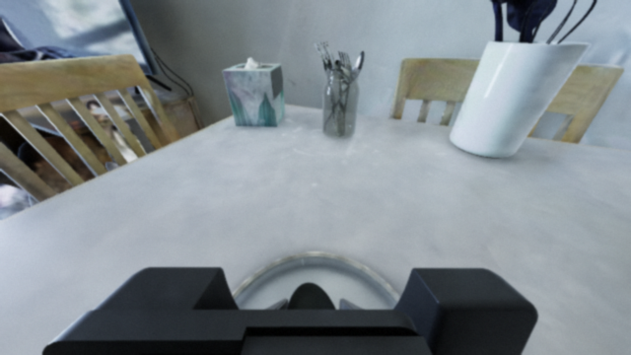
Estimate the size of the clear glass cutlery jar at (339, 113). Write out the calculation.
Actual size ≈ 13.2 cm
Endpoints: (337, 138), (343, 72)
Size in pixels = √((343 - 337)² + (138 - 72)²) = 66 px
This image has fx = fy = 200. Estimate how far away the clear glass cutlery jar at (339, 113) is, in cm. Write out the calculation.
Distance from the camera = focal length × actual size / size in pixels = 200 × 13.2 / 66 = 40.0 cm
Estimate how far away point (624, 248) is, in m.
0.227
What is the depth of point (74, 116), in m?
0.725
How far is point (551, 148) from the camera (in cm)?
41.8
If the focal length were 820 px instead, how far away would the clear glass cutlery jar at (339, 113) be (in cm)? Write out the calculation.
Distance from the camera = focal length × actual size / size in pixels = 820 × 13.2 / 66 = 164.0 cm
